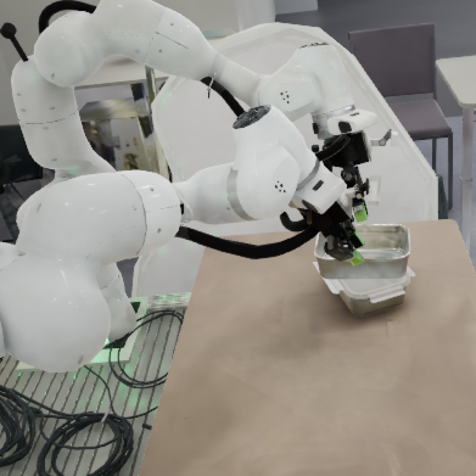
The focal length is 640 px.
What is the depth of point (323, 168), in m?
1.05
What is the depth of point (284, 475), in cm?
93.5
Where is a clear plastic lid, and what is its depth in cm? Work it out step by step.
Location: (376, 294)
Endpoints: (331, 291), (408, 282)
Span in pixels = √((408 - 331)² + (291 - 282)²) = 78 px
Actual span ≈ 14.8 cm
Distance from the camera = focal length × actual span / span in pixels = 640 × 14.8 / 78 = 121.4 cm
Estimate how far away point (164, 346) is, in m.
1.44
